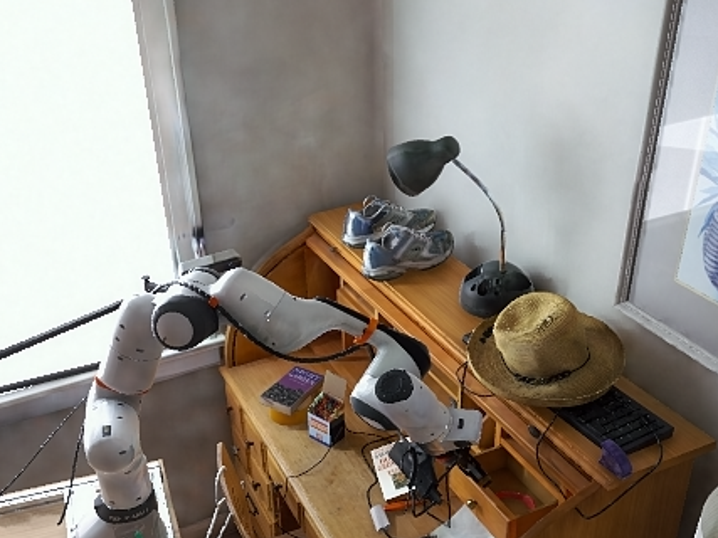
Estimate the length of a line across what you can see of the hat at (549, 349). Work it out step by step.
Physical span ≈ 21.4 cm
Opposite edges: (516, 402), (576, 307)
Apparent span = √((576 - 516)² + (402 - 307)²) = 112 px
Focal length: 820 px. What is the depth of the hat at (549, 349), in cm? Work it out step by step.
Depth = focal length × physical span / apparent span = 820 × 21.4 / 112 = 156.7 cm
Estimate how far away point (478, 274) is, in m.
1.905
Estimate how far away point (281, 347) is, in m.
1.492
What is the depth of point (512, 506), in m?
1.692
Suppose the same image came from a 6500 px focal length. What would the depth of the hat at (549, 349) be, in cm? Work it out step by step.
Depth = focal length × physical span / apparent span = 6500 × 21.4 / 112 = 1242.0 cm
